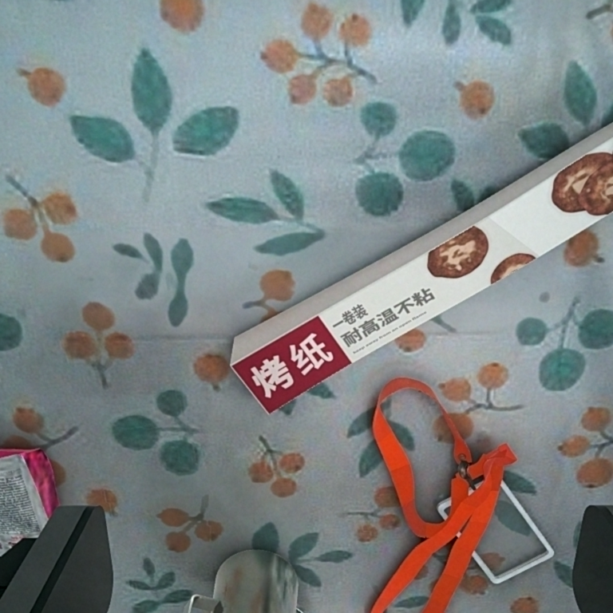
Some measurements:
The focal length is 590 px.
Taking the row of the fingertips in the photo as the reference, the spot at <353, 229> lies above it.
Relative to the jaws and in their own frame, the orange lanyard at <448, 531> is 4.2 in right, 9.8 in down and 11.3 in forward.
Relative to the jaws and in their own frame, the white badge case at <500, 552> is 6.0 in right, 11.0 in down and 11.7 in forward.
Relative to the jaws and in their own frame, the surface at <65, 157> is 6.6 in left, 1.4 in up and 12.2 in forward.
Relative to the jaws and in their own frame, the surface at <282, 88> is 0.9 in left, 3.1 in up and 12.1 in forward.
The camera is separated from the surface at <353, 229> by 15.9 in.
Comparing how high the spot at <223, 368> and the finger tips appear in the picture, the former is higher.
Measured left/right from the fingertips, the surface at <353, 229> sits 1.0 in right.
